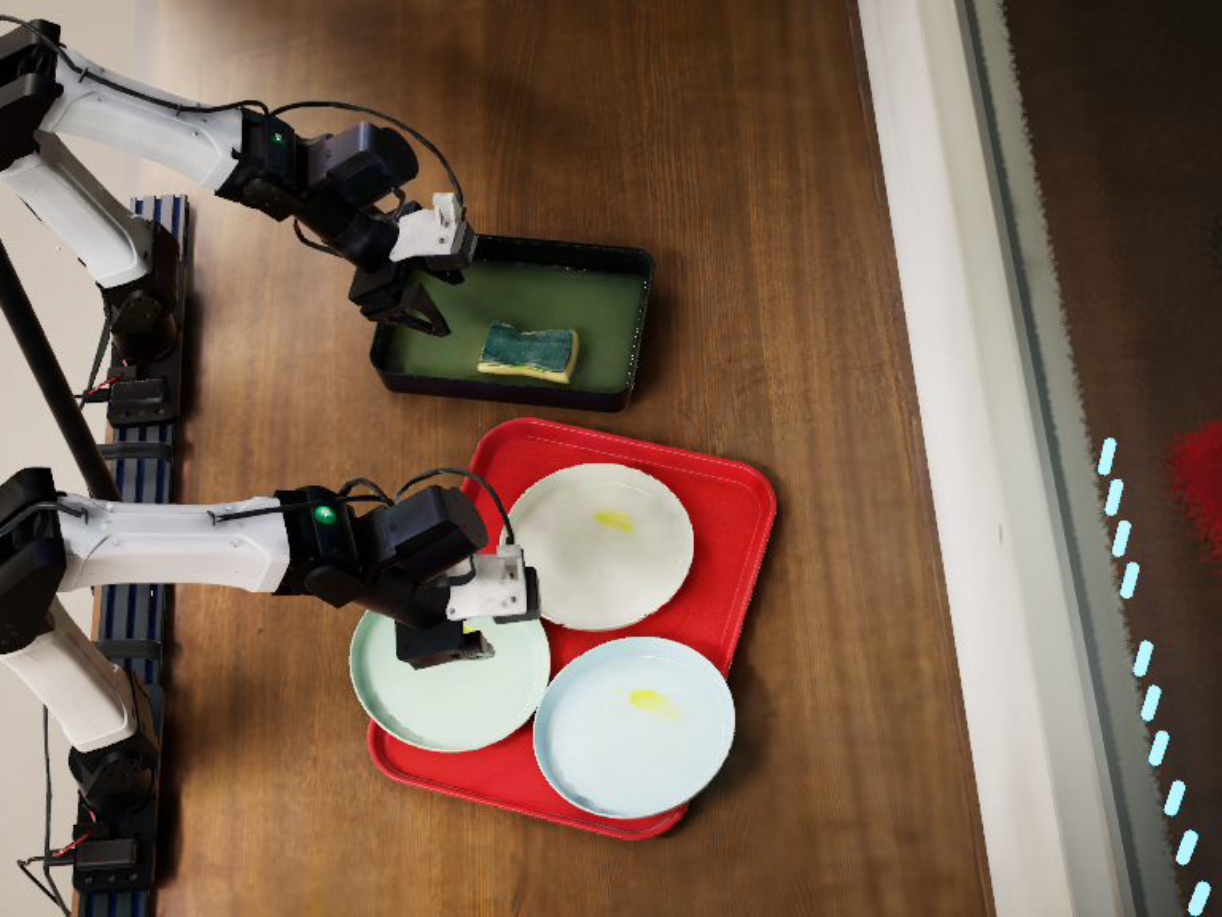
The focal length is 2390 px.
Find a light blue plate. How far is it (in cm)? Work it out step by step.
Pixel: (657, 733)
Endpoints: (564, 797), (704, 657)
Apparent size = sqrt((704 - 564)^2 + (797 - 657)^2) = 198 px
Actual size: about 18.1 cm
Distance = focal length * actual size / apparent size = 2390 * 18.1 / 198 = 218.5 cm
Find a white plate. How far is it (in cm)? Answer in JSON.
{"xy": [599, 532], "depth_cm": 229.2}
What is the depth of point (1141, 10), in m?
1.442
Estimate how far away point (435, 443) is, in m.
2.366
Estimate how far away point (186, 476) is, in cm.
235.7
